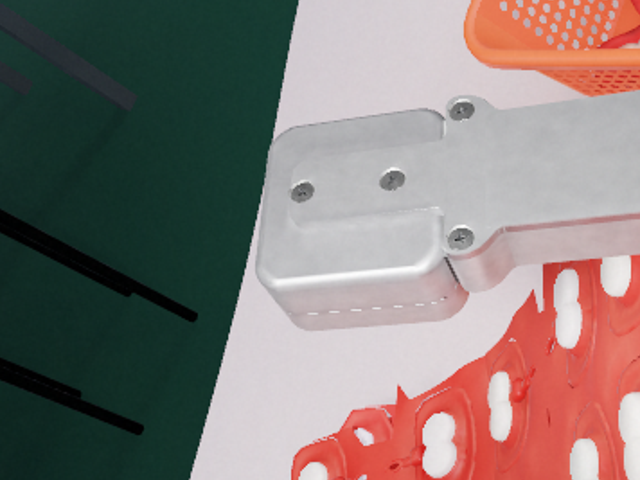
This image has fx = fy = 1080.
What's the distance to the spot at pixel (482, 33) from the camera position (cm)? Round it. The depth is 56 cm.
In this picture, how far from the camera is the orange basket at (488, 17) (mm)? 561 mm.
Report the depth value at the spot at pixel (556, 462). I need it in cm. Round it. Around 38 cm.
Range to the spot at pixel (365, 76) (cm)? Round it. Roughly 73 cm.
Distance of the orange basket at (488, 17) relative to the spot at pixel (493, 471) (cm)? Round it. About 24 cm.
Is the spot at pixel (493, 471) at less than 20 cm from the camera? no
